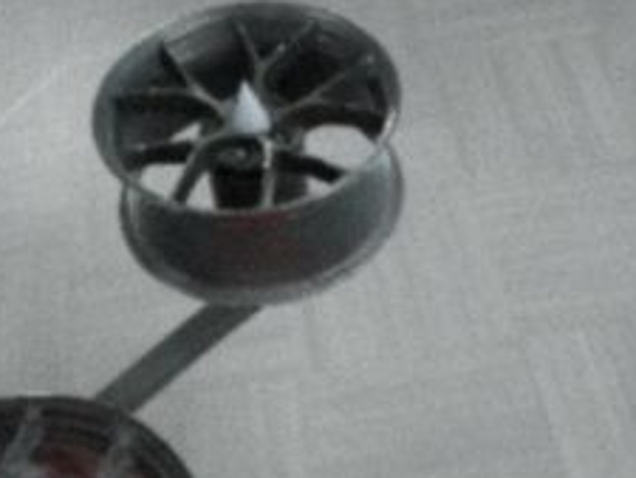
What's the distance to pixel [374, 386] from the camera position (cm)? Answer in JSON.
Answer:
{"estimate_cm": 261}
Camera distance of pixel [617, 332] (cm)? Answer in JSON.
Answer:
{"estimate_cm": 266}
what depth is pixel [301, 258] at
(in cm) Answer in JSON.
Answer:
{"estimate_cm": 169}
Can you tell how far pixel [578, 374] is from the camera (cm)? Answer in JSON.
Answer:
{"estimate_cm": 259}
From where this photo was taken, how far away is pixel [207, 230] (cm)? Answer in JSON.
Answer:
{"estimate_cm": 165}
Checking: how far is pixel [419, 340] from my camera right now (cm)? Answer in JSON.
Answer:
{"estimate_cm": 268}
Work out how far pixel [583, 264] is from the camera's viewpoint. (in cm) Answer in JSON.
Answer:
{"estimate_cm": 280}
